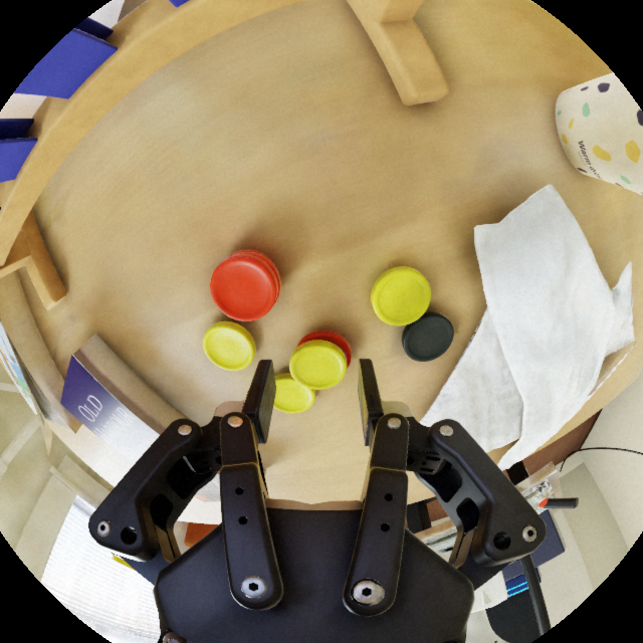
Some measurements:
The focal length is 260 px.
[INFO] the yellow disc at (x=304, y=364) camera range: 14.2 centimetres
[INFO] the white cloth at (x=525, y=384) camera range: 14.1 centimetres
[INFO] the black disc at (x=417, y=342) camera range: 14.3 centimetres
[INFO] the purple book at (x=127, y=398) camera range: 14.5 centimetres
[INFO] the spot at pixel (x=427, y=202) camera range: 11.2 centimetres
[INFO] the spot at pixel (x=528, y=386) camera range: 14.1 centimetres
